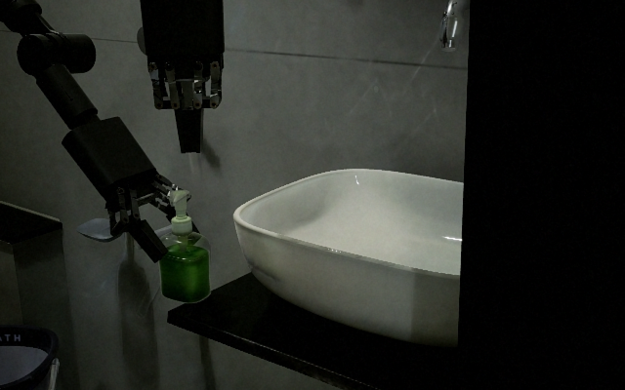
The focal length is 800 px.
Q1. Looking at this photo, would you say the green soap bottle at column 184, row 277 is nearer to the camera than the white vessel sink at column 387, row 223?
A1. yes

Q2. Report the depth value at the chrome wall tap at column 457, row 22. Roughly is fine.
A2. roughly 1.1 metres

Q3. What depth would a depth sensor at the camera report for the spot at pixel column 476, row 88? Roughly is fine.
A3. roughly 0.6 metres

